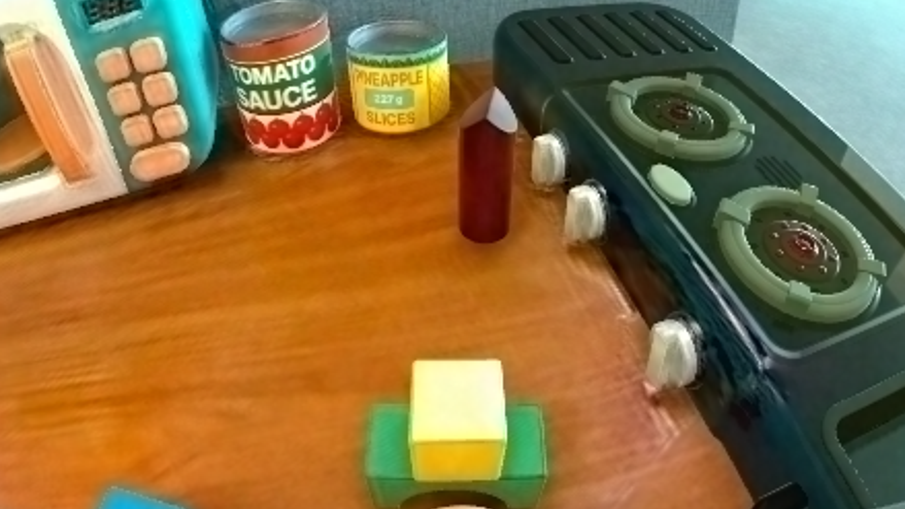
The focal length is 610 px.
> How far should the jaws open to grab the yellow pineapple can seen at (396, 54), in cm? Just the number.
6.1
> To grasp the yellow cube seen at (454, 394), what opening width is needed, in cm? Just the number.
2.8
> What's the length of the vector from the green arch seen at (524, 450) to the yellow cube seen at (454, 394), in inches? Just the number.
1.5
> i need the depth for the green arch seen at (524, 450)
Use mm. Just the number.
203
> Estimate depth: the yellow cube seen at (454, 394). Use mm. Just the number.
187
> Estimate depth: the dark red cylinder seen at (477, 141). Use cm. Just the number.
27.2
